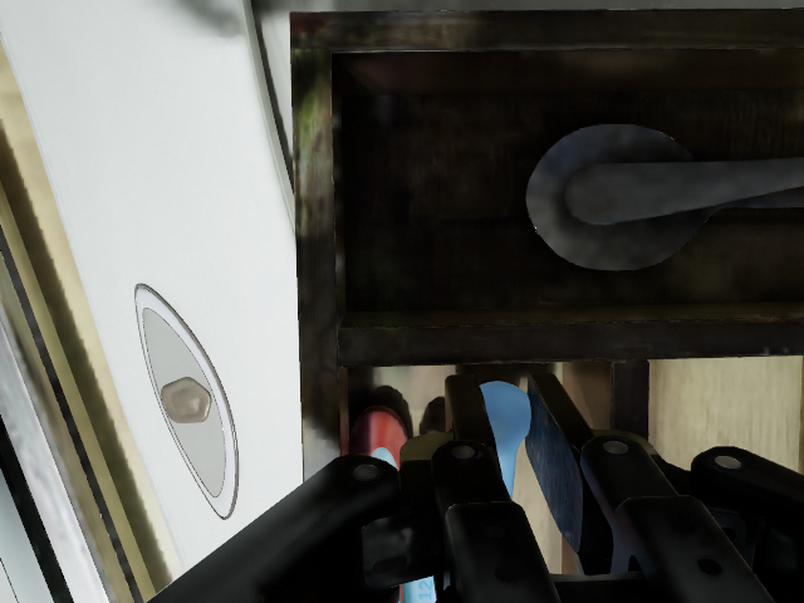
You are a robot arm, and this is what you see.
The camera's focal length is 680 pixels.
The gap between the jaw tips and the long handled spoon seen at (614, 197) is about 6.2 cm.
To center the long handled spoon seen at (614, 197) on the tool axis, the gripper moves 3.1 cm to the right and 5.1 cm up.
